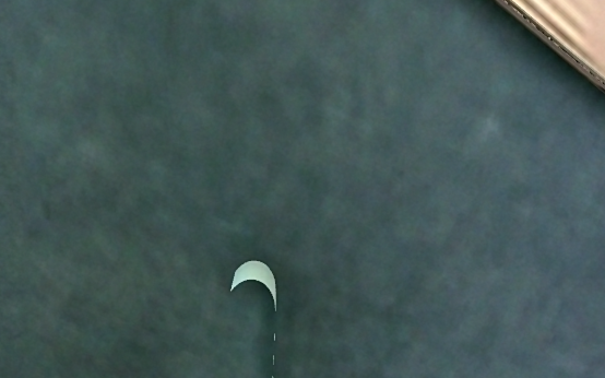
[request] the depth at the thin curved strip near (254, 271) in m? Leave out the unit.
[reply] 0.168
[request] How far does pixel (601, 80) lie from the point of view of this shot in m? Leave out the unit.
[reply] 0.162
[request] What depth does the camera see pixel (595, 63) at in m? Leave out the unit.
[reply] 0.158
